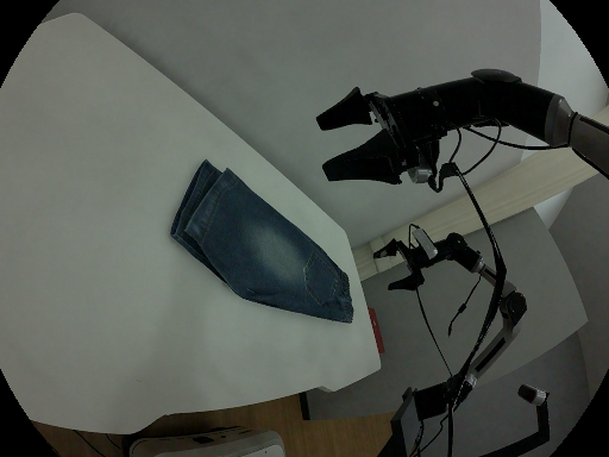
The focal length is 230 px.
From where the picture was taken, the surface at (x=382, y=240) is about 130.9 centimeters away.
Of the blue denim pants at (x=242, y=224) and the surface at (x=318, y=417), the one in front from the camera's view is the blue denim pants at (x=242, y=224).
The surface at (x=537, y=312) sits 70.4 centimeters from the camera.
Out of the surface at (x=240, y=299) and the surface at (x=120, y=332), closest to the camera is the surface at (x=120, y=332).
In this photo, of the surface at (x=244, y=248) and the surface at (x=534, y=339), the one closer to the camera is the surface at (x=244, y=248).
